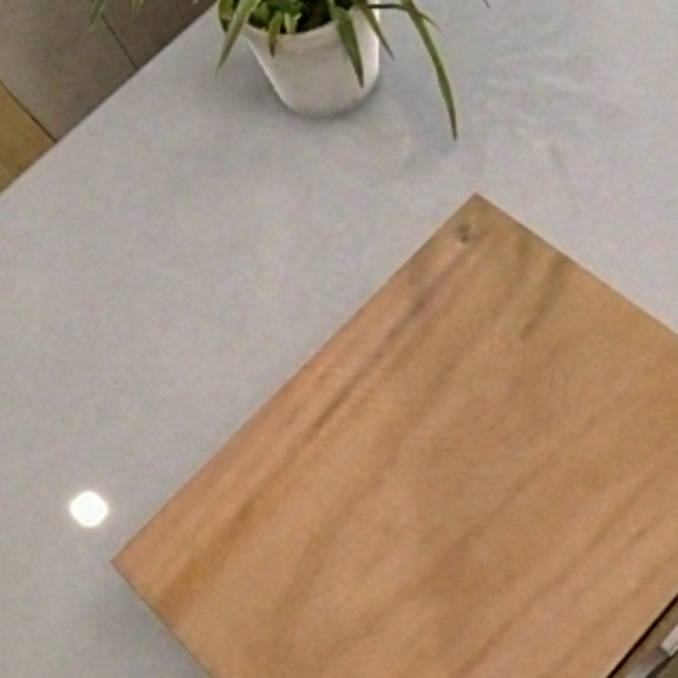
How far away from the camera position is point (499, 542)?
444 millimetres

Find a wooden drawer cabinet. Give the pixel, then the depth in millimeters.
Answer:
(597,540), 434 millimeters

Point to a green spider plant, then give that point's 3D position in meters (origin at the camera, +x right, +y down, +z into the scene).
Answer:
[324,9], at (-0.012, -0.311, 0.781)

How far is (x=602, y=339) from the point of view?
0.48 metres

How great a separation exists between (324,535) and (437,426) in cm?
9.7

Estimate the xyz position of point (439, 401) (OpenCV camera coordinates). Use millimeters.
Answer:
(64, 41, 488)

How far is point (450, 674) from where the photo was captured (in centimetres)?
41.9

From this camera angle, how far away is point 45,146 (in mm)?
1952

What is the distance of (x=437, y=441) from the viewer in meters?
0.48

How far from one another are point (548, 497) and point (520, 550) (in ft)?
0.12

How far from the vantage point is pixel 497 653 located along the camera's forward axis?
41.9 cm

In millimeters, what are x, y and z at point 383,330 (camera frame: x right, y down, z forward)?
(31, -4, 515)

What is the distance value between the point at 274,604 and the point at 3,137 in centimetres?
183.7

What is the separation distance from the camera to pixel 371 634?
1.430 feet

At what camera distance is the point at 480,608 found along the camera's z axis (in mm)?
430

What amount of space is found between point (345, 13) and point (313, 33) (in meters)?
0.03
